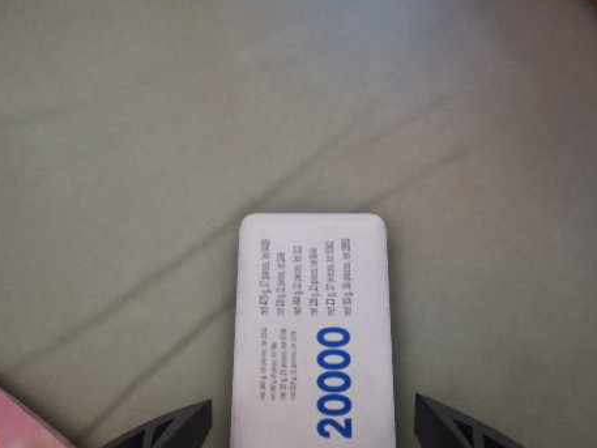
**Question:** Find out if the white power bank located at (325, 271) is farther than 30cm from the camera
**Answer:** No.

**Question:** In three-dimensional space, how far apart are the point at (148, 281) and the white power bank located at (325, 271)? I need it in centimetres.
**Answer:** About 9.2cm.

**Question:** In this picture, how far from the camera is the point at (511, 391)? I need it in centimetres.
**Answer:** About 17.7cm.

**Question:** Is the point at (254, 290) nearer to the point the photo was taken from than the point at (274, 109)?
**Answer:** Yes.

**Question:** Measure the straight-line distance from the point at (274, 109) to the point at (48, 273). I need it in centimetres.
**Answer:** About 14.5cm.

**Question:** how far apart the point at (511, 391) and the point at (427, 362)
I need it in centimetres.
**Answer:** About 4.0cm.

